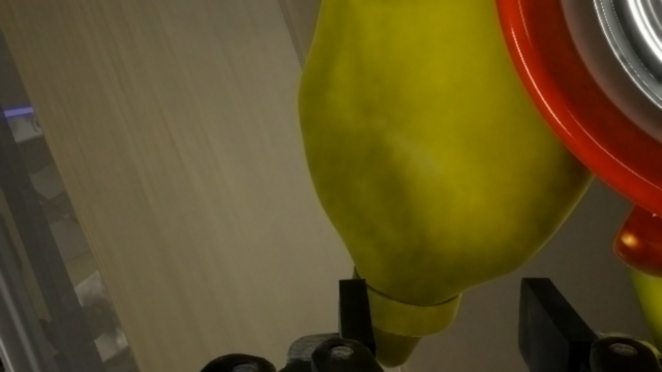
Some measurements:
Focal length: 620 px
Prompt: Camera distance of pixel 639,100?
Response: Its depth is about 11.5 centimetres.

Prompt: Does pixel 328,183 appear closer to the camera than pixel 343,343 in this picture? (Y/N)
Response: N

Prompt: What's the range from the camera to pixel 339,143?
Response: Close to 16.6 centimetres.

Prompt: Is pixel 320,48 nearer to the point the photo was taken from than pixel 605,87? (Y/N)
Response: N

